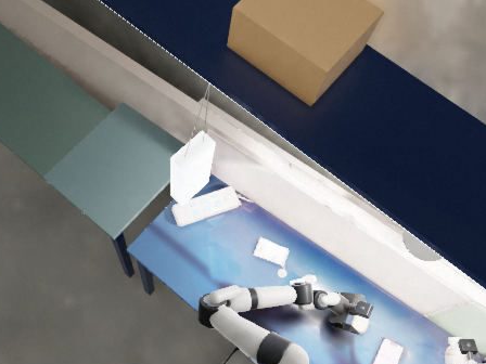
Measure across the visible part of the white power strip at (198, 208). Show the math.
True size ≈ 24.1 cm
Opposite edges: (174, 216), (240, 195)
Size in pixels = sqrt((240 - 174)^2 + (216 - 195)^2) = 69 px
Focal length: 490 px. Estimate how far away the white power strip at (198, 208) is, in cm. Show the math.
Distance from the camera = focal length * true size / size in pixels = 490 * 24.1 / 69 = 171.1 cm
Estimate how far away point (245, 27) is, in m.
1.022
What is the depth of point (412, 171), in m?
1.027
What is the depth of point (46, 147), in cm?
174.4
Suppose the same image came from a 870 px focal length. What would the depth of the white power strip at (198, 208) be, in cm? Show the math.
Distance from the camera = focal length * true size / size in pixels = 870 * 24.1 / 69 = 303.9 cm
